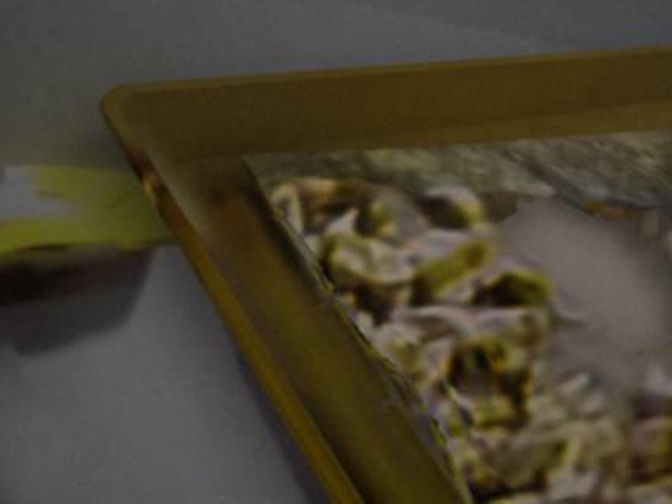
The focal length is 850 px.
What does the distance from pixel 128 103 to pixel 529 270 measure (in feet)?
0.28

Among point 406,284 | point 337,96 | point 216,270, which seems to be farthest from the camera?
point 337,96

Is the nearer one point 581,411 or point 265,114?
point 581,411

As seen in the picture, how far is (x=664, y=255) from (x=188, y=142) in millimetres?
113

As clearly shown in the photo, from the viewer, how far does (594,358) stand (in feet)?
0.53

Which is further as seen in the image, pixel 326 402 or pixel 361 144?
pixel 361 144

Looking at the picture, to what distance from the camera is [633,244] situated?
0.20 metres

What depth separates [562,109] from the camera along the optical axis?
22.3cm

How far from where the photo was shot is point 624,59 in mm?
230

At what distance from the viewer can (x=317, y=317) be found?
0.501 feet

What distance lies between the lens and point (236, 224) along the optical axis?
0.529ft

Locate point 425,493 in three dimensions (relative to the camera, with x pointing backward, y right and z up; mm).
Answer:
(-138, 15, -39)

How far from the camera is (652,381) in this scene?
0.16 m

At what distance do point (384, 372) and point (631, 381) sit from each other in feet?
0.16

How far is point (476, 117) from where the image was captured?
0.21 metres

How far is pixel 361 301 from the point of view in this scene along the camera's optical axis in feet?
0.50

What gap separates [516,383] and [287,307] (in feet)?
0.14

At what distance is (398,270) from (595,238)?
0.06 meters

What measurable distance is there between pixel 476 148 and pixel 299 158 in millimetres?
46

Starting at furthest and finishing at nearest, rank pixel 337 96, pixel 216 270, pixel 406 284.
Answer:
1. pixel 337 96
2. pixel 406 284
3. pixel 216 270

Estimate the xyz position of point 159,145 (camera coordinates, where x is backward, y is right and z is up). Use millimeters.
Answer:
(-163, -34, 20)

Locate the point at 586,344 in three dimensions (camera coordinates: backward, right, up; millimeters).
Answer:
(-163, 48, -18)

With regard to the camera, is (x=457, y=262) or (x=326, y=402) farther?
(x=457, y=262)
